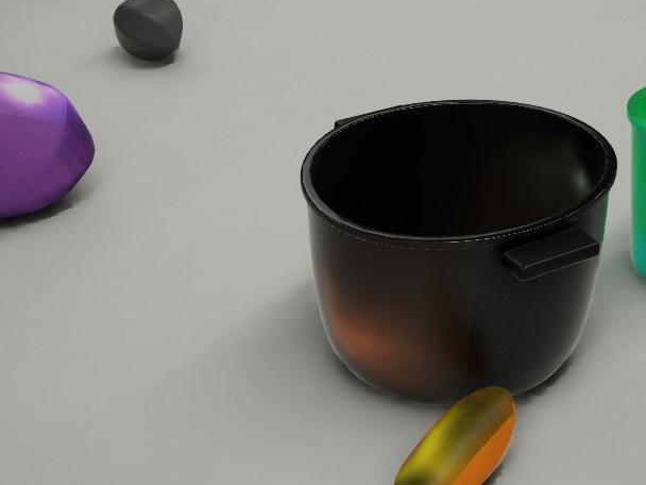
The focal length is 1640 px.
sensor-to-black pot at (421, 229) distance = 69.3 cm
est. distance the purple toy at (40, 140) to the small elongated toy at (460, 461) = 26.4 cm
the purple toy at (40, 140) camera depth = 72.4 cm
the small elongated toy at (460, 461) depth from viewpoint = 56.3 cm
the spot at pixel (153, 438) distance from lens = 60.3 cm
distance from camera to the spot at pixel (556, 446) = 59.8 cm
